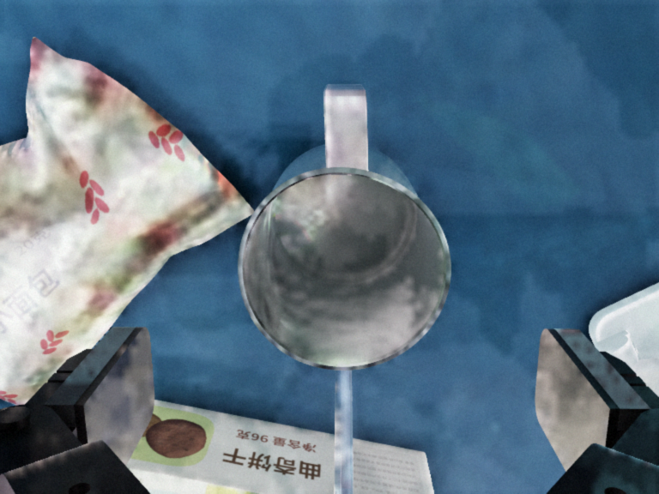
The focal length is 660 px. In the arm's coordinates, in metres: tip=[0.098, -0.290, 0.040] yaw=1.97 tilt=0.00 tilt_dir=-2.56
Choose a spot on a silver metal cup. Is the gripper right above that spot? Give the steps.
Silver metal cup: pixel (321, 286)
Spot straight below the gripper: (342, 221)
Gap right in the image ≈ -0.009 m
Gap up in the image ≈ -0.026 m
Image right, in the arm's axes = (cos(yaw), sin(yaw)) = (cos(1.97), sin(1.97)) = (-0.389, 0.921)
Image up, in the arm's axes = (-sin(yaw), cos(yaw)) = (-0.921, -0.389)
Move = gap right × image right + gap up × image up = -0.009 × (-0.389, 0.921) + (-0.026) × (-0.921, -0.389) = (0.027, 0.002) m
Goal = tip + move = (0.098, -0.290) + (0.027, 0.002) = (0.125, -0.288) m
Distance to move = √(0.027² + 0.002²) = 0.027 m
Lined up (within 0.02 m)? 0.027 ≥ 0.02, so no
